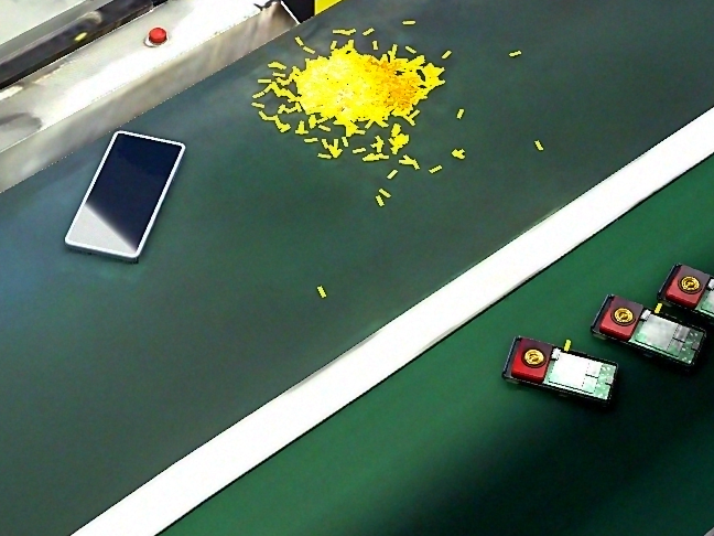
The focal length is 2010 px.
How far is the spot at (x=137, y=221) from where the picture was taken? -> 216 cm
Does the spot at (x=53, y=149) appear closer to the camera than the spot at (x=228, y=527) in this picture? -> no
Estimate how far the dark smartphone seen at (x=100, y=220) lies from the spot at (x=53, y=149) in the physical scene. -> 12 cm
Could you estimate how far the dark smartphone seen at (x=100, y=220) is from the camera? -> 216 cm
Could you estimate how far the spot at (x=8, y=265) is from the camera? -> 213 cm
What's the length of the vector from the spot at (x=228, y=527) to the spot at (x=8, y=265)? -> 40 cm
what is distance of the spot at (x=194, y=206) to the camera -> 219 cm
